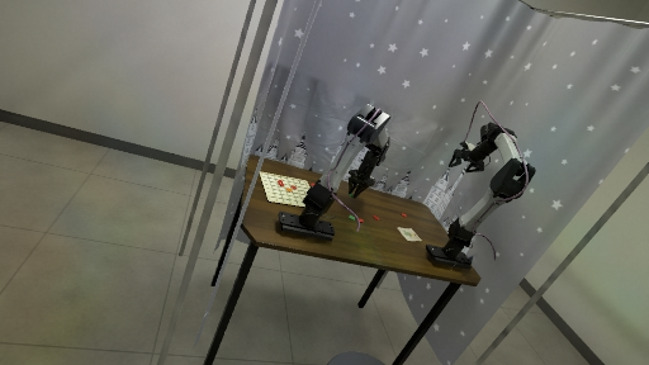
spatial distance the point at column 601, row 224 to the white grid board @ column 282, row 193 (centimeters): 113
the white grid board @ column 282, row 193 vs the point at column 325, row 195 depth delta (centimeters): 24
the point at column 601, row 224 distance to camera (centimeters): 122
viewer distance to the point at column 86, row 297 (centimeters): 153
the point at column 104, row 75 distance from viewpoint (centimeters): 234
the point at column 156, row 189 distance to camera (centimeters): 237
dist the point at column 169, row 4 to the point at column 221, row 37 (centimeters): 35
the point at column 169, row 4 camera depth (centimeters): 222
